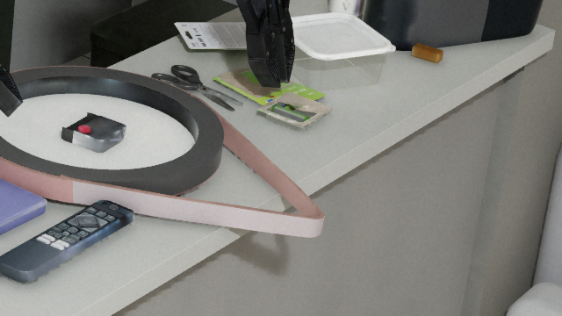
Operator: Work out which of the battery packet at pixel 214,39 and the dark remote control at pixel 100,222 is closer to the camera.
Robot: It looks like the dark remote control is nearer.
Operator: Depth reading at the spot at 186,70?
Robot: 2.84 m or so.
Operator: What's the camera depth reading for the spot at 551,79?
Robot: The spot at 551,79 sits about 3.26 m away.
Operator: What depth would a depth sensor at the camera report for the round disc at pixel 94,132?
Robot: Roughly 2.59 m.
